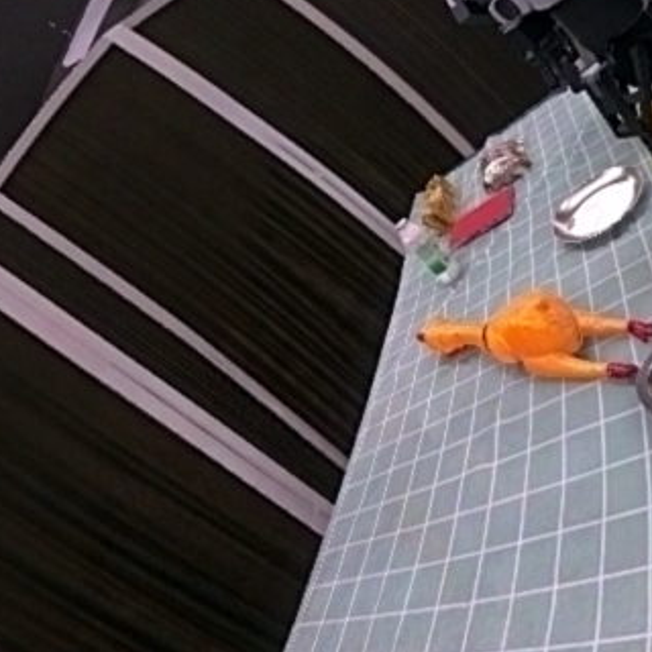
Operator: Distance of the shallow silver dish at (618, 188) from the lens, in cm? Return JSON.
Robot: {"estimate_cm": 65.3}
Operator: What's the camera depth reading for the surface at (377, 9), in cm? Return JSON.
Robot: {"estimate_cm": 148.9}
Operator: what is distance of the orange rubber chicken at (549, 345) to the camera
[cm] Return JSON.
Robot: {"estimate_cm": 51.0}
Operator: Find the real distance, not the image one, between the surface at (166, 600) and the orange rubber chicken at (549, 345). [cm] Return JSON.
Robot: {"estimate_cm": 62.3}
Operator: How far from the camera would you say the surface at (166, 600) is, in cm? Return JSON.
Robot: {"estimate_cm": 73.3}
Operator: Between the surface at (170, 115) and the surface at (174, 435), which is further from where the shot was taken? Return JSON.
Robot: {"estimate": "surface at (170, 115)"}
Operator: Which one is less deep in the scene, the surface at (225, 430) or the surface at (302, 428)? Return JSON.
Robot: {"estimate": "surface at (225, 430)"}
